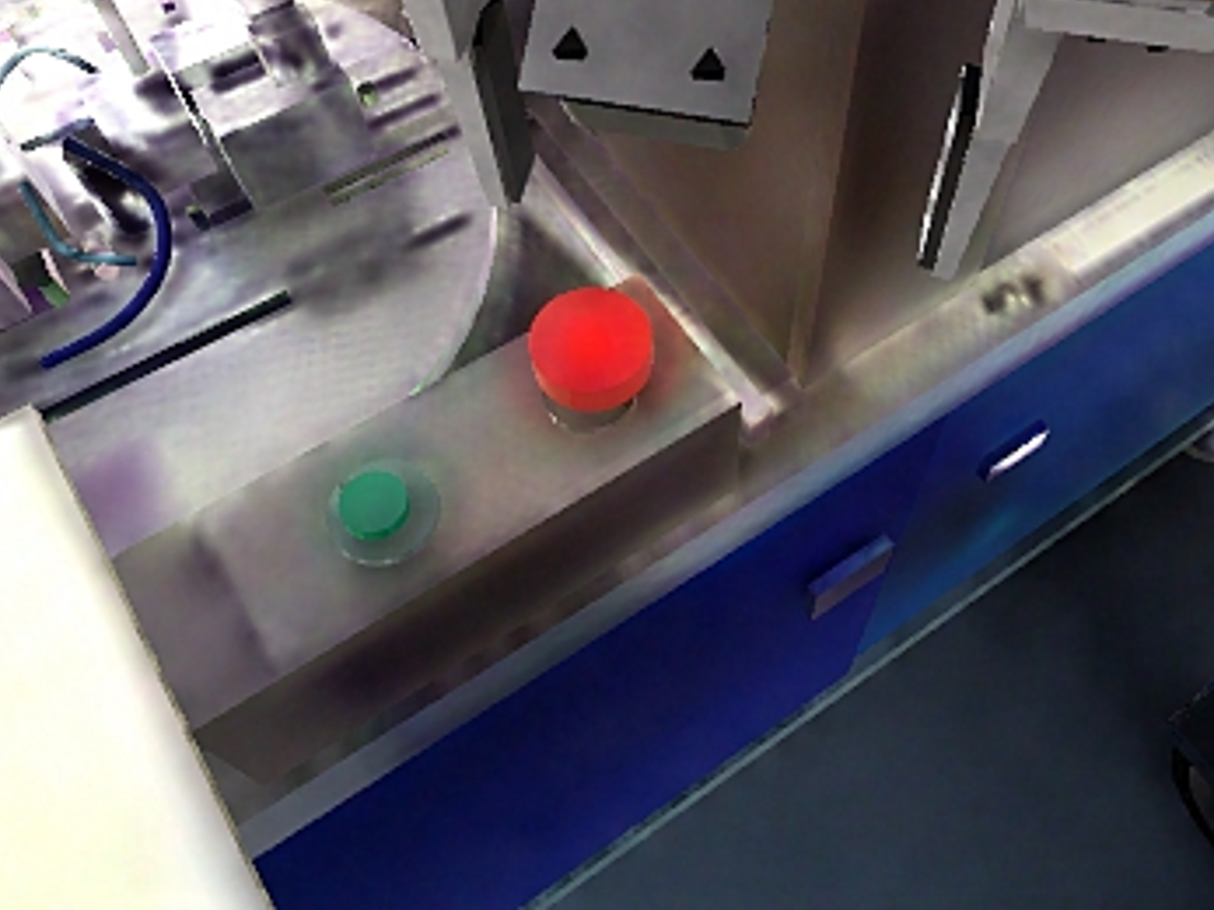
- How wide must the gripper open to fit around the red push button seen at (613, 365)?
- 36 mm
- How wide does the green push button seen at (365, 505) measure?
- 20 mm
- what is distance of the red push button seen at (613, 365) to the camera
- 340 mm
